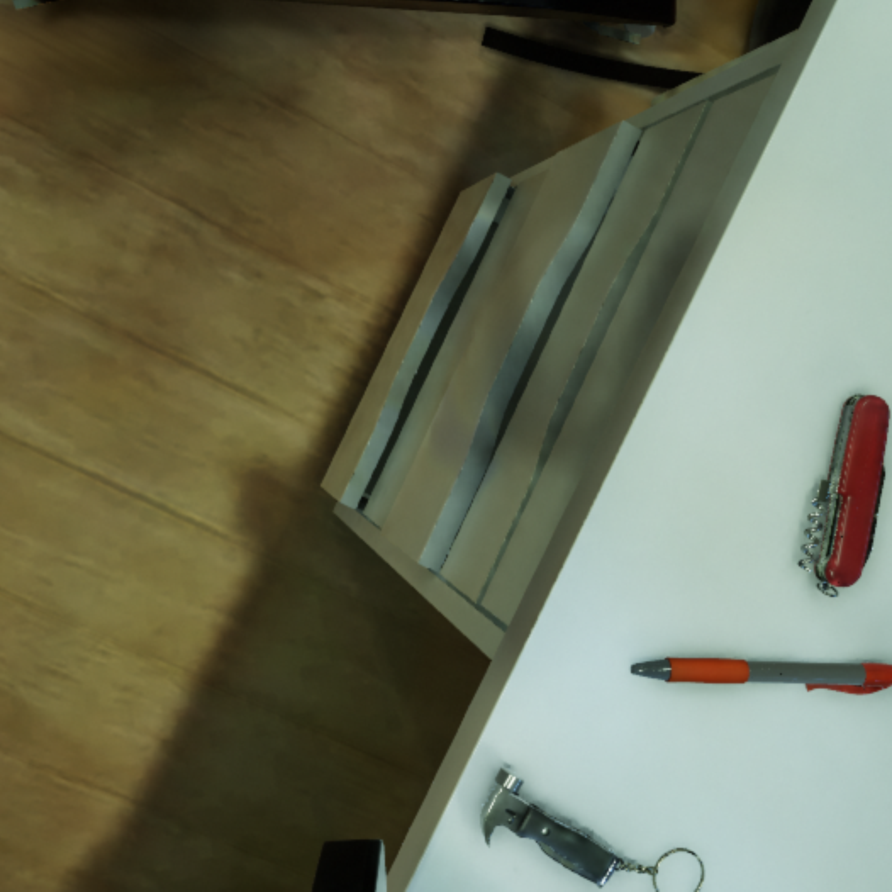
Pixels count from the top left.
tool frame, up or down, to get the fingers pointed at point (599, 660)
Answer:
Down
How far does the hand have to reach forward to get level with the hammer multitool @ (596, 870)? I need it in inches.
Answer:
Roughly 15.3 in
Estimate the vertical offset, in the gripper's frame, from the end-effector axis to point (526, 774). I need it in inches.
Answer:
6.2 in down
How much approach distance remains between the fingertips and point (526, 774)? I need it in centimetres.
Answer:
Roughly 40.3 cm
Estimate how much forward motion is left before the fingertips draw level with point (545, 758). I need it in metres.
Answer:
Roughly 0.405 m
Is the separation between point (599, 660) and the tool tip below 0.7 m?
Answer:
Yes
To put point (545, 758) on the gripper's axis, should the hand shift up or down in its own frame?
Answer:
Down
